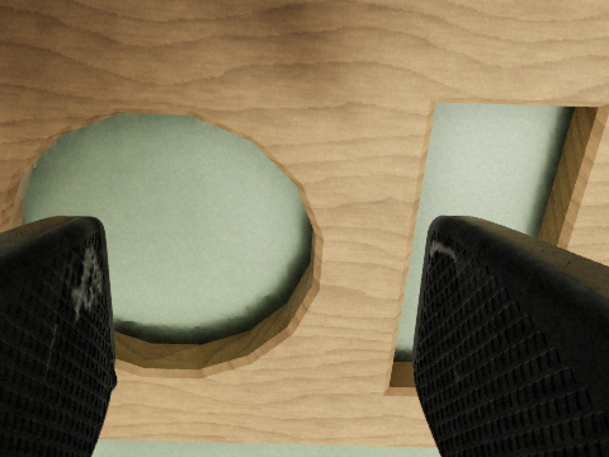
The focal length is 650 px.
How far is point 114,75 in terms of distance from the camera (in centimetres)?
11.6

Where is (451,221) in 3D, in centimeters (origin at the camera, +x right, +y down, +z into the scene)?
(1.5, -0.1, 6.9)

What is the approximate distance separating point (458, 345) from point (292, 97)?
0.07 metres

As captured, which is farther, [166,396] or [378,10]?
[166,396]

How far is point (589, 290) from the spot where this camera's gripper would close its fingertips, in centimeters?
4.5

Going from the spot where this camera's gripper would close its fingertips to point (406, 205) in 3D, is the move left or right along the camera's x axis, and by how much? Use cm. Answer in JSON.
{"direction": "right", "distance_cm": 2.6}

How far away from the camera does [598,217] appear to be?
13.5 centimetres

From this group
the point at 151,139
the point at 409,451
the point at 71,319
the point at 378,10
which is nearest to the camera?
the point at 71,319

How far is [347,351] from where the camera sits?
0.15m

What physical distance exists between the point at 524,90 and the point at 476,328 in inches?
2.84

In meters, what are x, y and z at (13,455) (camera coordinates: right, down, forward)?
(-0.024, 0.018, 0.052)

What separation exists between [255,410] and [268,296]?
29 millimetres

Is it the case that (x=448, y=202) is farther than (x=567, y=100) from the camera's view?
Yes

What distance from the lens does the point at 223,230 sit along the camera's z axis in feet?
0.49

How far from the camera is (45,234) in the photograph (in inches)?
2.34

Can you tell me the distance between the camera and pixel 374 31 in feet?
0.37

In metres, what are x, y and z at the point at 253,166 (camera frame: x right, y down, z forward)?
(-0.011, -0.013, 0.142)

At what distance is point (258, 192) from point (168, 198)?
0.02 m

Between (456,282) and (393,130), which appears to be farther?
(393,130)

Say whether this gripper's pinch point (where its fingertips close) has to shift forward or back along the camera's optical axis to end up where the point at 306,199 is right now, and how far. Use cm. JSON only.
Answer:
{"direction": "forward", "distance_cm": 4.8}

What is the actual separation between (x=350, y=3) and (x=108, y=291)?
6.5 cm

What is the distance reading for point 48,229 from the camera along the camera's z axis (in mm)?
62

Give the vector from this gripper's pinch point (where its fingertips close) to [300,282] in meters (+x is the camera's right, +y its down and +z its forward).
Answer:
(0.005, 0.005, 0.070)

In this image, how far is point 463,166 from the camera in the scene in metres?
0.14

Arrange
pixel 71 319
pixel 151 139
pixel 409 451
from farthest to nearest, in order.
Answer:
pixel 409 451 > pixel 151 139 > pixel 71 319

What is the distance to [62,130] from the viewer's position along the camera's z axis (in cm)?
12.1

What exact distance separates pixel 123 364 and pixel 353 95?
0.08 meters
